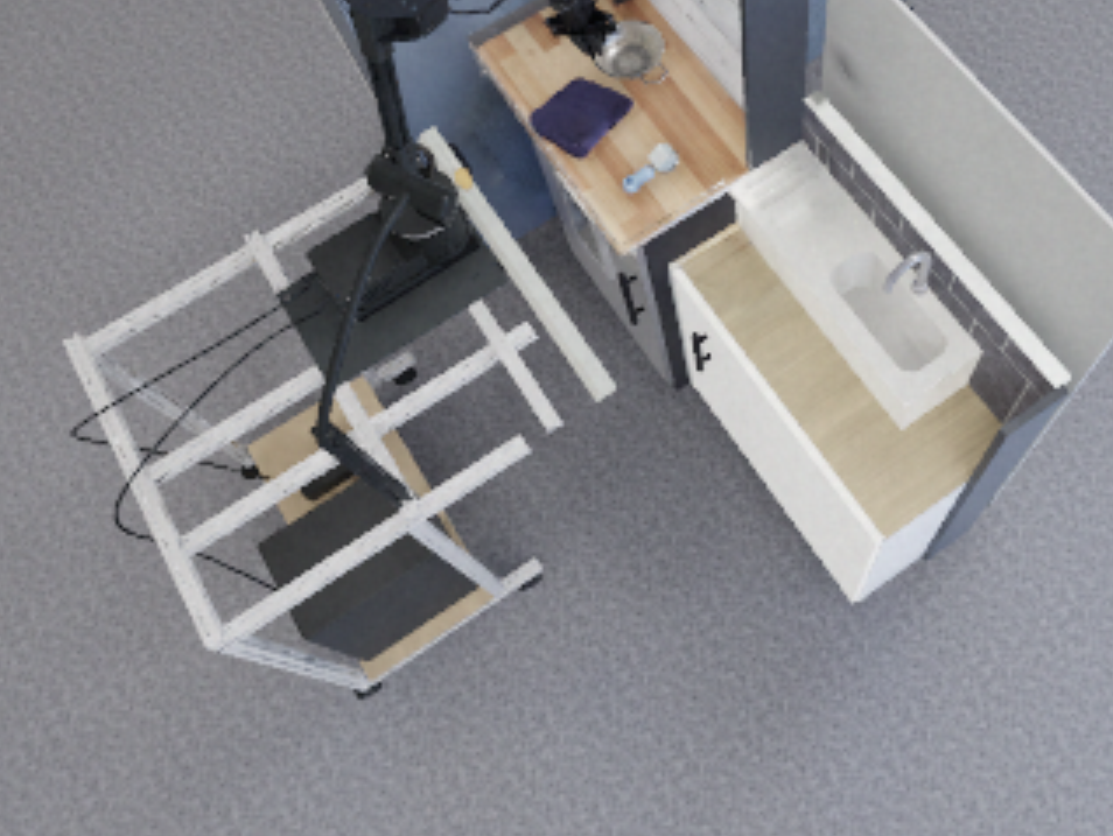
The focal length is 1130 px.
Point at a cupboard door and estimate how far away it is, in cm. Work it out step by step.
Position in the image: (834, 526)
Endpoints: (679, 311), (867, 570)
Span in pixels = √((867 − 679)² + (570 − 311)²) = 320 px
Actual span ≈ 46.5 cm
Depth = focal length × actual span / span in pixels = 1130 × 46.5 / 320 = 164.2 cm
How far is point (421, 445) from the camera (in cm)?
198.7
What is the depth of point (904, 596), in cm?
184.0
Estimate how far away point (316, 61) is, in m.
2.342
